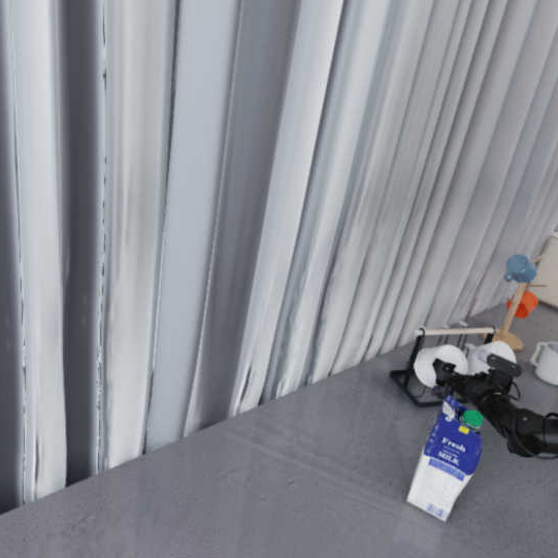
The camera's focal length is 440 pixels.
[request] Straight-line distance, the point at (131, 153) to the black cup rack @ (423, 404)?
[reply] About 87.8 cm
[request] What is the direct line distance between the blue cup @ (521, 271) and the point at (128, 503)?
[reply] About 120.5 cm
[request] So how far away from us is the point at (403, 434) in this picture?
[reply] About 97.2 cm
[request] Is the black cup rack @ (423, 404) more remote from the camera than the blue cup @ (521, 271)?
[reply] No
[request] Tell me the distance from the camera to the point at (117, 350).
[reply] About 67.5 cm
